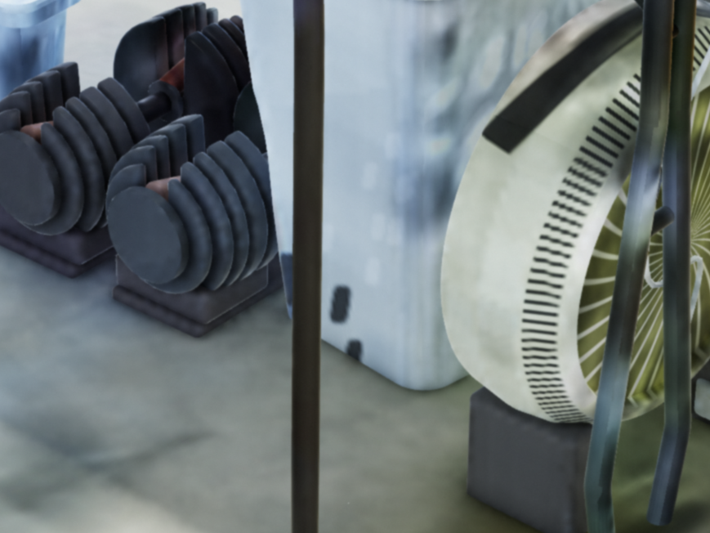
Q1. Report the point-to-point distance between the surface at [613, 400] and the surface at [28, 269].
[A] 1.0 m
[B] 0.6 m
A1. [A] 1.0 m

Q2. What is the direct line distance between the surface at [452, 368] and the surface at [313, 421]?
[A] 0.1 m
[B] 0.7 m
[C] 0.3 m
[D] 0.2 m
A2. [B] 0.7 m

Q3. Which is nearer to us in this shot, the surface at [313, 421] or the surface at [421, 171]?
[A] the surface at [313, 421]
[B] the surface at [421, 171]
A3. [A] the surface at [313, 421]

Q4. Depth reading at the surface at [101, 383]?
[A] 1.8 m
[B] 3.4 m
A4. [B] 3.4 m

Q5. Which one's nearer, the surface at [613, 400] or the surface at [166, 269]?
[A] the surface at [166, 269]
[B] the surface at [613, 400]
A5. [B] the surface at [613, 400]

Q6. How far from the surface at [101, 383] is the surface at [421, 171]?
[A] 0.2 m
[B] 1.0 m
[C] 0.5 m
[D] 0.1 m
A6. [C] 0.5 m

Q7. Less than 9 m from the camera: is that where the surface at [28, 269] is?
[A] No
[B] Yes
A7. [B] Yes

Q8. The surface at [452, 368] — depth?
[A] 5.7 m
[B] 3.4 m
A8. [B] 3.4 m

